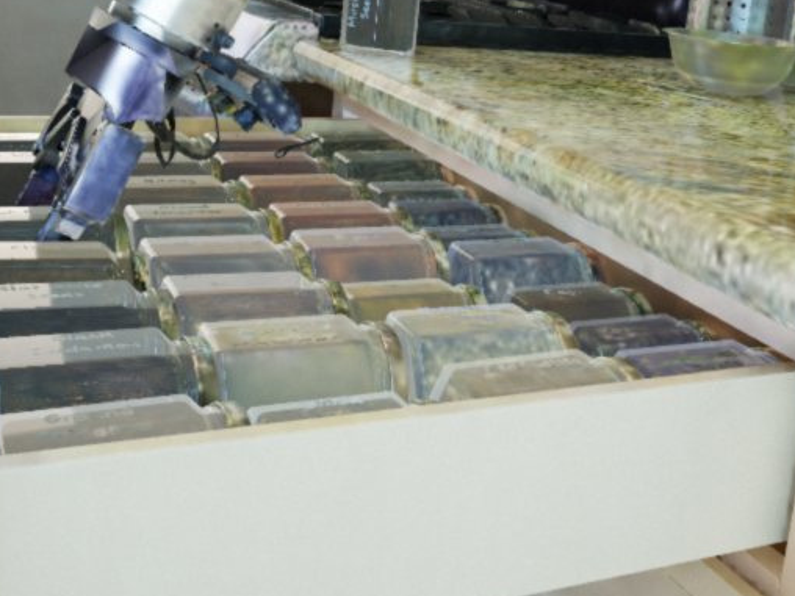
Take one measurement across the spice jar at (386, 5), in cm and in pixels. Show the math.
Physical size ≈ 7.3 cm
Opposite edges: (342, 1), (419, 8)
Size in the image = √((419 − 342)² + (8 − 1)²) = 77 px
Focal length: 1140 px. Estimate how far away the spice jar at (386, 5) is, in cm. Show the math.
Depth = focal length × physical size ÷ size in the image = 1140 × 7.3 ÷ 77 = 108.1 cm
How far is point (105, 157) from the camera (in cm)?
69.1
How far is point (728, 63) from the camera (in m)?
1.04
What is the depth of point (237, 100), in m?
0.80
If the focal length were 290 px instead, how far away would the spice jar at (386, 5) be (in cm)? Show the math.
Depth = focal length × physical size ÷ size in the image = 290 × 7.3 ÷ 77 = 27.5 cm
